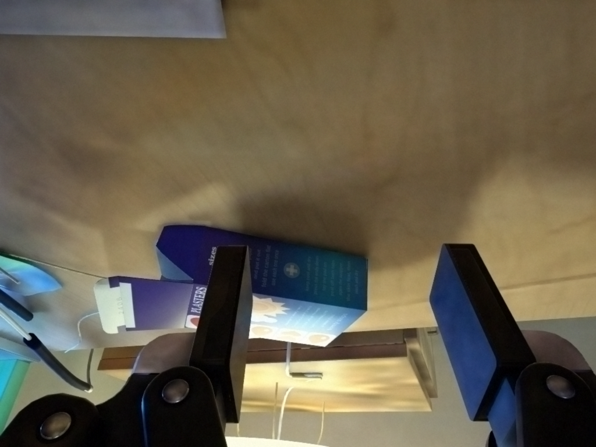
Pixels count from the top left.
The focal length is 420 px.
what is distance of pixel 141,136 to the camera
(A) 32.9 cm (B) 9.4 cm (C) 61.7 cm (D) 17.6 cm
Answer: (D)
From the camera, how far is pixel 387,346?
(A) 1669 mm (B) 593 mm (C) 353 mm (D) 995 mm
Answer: (B)
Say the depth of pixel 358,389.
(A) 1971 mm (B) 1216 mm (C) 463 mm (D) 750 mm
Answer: (D)
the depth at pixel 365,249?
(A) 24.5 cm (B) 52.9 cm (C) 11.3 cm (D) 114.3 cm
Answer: (A)
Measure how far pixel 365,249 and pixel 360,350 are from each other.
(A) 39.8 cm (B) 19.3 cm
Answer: (A)
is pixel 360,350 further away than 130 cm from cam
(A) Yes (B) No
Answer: (B)
